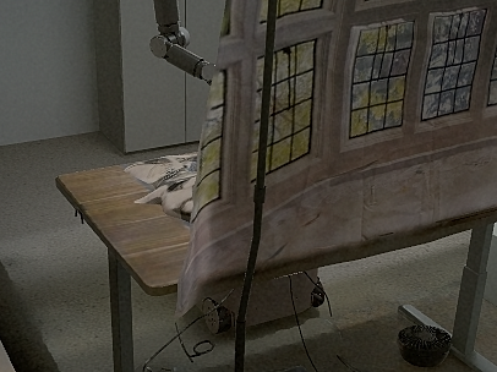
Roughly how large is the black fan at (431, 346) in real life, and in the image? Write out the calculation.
Physical size ≈ 19.9 cm
Edge pixels: (397, 346), (451, 346)
Size in the image = 451 - 397 = 54 px
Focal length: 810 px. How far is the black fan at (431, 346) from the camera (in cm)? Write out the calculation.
Depth = focal length * physical size / size in the image = 810 * 19.9 / 54 = 298.5 cm
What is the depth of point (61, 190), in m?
2.375
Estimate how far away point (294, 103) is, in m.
1.830
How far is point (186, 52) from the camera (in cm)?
263.7
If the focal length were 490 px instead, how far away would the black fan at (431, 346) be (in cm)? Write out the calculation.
Depth = focal length * physical size / size in the image = 490 * 19.9 / 54 = 180.6 cm
